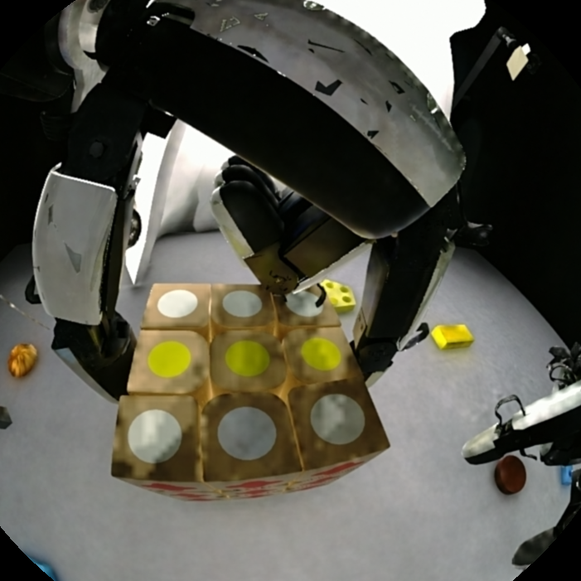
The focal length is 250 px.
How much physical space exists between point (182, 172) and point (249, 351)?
1.070 feet

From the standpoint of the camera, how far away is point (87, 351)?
5.9 centimetres

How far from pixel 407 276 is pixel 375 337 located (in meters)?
0.029

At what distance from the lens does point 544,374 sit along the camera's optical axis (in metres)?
0.248

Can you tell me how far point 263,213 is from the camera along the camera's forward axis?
0.084 meters

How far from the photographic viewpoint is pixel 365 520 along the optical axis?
11.8 cm

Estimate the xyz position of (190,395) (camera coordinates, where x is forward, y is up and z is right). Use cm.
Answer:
(7.5, -3.5, -3.4)

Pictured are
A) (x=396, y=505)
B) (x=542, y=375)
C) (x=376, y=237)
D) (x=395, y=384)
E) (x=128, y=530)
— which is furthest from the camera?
(x=542, y=375)

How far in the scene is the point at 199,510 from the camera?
0.366 ft

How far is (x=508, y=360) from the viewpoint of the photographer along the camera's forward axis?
0.266m

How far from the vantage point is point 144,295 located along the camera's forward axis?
0.859 feet

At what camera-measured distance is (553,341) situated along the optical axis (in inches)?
12.76

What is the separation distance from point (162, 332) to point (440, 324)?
13.41 inches

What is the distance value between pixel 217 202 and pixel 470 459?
0.199 meters

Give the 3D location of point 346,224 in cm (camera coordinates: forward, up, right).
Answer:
(5.3, 1.5, 1.2)

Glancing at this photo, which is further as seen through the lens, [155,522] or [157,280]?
[157,280]

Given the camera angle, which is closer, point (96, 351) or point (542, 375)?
point (96, 351)
